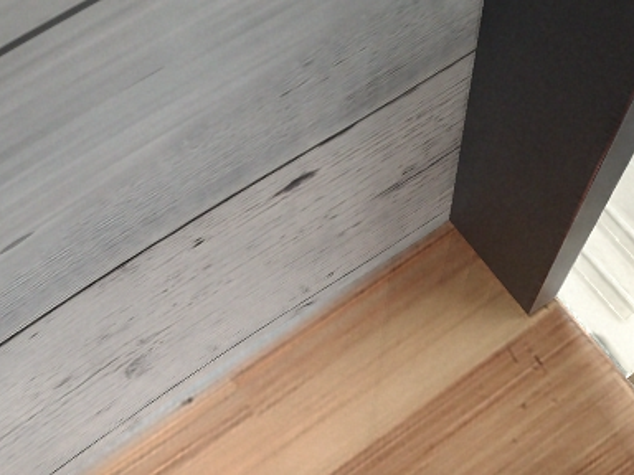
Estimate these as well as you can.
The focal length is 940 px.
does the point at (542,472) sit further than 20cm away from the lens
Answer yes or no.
yes
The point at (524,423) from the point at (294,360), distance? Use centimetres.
Just about 8.4cm.
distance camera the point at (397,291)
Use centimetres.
34.7cm.
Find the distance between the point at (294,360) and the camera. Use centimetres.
Roughly 34.0cm.
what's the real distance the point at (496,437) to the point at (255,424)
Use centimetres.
Just about 8.5cm.
